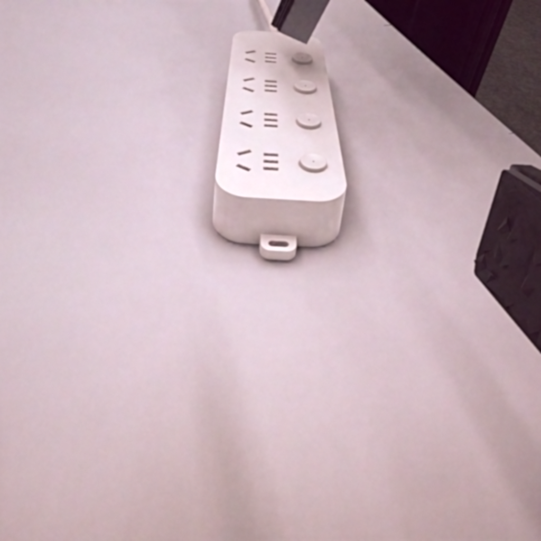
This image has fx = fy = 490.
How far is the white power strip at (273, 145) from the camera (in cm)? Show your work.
Real span ~ 6.7 cm
Edges: (219, 139), (341, 154)
Apparent span = sqrt((341 - 219)**2 + (154 - 139)**2) = 123 px
Depth = focal length * real span / apparent span = 490 * 6.7 / 123 = 26.7 cm
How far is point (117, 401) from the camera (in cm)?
19.2
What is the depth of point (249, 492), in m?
0.172
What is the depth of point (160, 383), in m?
0.199
